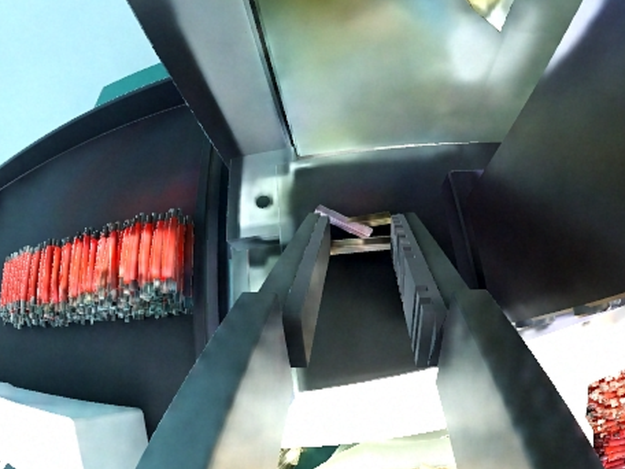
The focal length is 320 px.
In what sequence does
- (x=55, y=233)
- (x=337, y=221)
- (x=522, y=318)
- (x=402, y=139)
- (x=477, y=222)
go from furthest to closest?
(x=55, y=233) → (x=402, y=139) → (x=337, y=221) → (x=477, y=222) → (x=522, y=318)

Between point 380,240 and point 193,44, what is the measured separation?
0.271ft

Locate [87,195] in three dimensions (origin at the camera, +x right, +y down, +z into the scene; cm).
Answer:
(-18.1, -3.5, 20.8)

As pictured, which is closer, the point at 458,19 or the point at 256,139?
the point at 458,19

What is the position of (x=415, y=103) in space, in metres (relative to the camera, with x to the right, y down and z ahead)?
(0.037, -0.050, 0.108)

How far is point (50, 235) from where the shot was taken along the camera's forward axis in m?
0.204

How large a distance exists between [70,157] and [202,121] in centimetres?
22.8

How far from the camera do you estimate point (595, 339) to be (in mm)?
88

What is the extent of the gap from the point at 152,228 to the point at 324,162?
87mm

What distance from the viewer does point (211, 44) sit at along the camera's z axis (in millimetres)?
77

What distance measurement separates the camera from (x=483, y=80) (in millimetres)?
93

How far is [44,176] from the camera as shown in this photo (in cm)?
23.3

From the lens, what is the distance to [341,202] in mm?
115

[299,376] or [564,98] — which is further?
[299,376]

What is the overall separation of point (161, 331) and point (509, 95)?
0.204 metres

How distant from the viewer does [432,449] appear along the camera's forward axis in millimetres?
100

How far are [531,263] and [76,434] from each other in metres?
0.176

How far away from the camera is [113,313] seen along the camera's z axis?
6.08 inches

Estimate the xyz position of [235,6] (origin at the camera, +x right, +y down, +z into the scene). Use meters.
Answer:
(-0.022, -0.059, 0.067)

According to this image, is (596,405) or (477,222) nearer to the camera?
(477,222)

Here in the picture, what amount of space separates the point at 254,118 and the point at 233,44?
33 millimetres

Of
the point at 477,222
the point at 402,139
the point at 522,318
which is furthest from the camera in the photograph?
the point at 402,139

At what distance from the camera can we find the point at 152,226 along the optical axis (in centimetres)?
14.0
